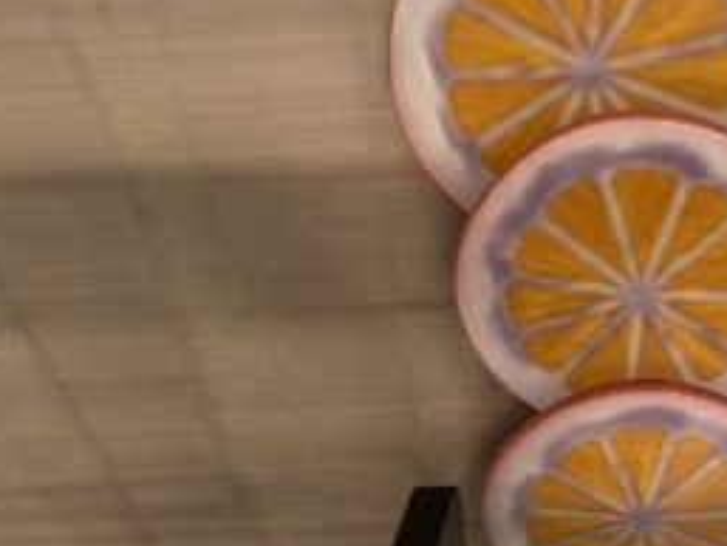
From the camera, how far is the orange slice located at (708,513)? Approx. 11.1 cm.
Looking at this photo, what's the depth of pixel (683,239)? Approx. 9.5 cm.
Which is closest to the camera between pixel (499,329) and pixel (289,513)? Pixel (499,329).
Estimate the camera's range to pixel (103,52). Approx. 12.3 cm.
